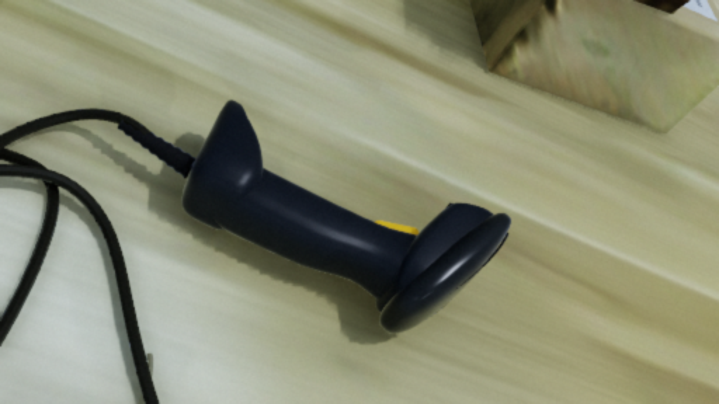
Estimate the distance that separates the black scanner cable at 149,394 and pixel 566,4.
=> ~421 mm
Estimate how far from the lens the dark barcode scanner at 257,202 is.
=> ~409 mm
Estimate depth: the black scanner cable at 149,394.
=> ~354 mm
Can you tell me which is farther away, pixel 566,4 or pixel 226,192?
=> pixel 566,4
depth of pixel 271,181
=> ~418 mm
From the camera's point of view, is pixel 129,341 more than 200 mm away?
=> yes
